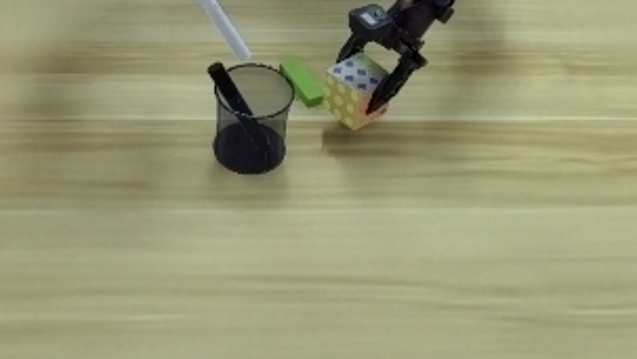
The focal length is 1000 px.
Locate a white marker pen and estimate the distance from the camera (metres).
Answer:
(225, 28), 1.024 metres

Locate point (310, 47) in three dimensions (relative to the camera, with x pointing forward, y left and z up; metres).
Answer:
(1.273, 0.011, 0.169)

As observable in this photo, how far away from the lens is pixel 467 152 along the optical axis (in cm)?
117.6

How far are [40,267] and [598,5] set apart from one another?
0.84m

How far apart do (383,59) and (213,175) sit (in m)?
0.30

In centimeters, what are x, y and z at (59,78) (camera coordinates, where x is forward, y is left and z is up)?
(118.1, 31.1, 12.1)

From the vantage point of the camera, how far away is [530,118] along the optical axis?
4.027 ft

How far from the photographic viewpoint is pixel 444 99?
1.23 metres

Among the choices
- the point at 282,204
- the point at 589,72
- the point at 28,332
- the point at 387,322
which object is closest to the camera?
the point at 28,332

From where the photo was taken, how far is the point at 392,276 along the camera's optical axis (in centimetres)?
103.9

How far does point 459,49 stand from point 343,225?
349 millimetres

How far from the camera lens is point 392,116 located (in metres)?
1.20

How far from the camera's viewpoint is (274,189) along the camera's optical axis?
1100mm

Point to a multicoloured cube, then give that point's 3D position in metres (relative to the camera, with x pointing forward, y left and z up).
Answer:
(343,87), at (1.106, -0.028, 0.102)

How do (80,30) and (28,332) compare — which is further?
(80,30)

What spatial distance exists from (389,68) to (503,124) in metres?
0.16

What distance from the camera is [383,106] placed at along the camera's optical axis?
1.14 metres

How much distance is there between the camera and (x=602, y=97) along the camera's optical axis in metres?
1.27

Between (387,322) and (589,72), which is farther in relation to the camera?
(589,72)

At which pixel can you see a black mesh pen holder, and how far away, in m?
(263, 91), 1.123 m
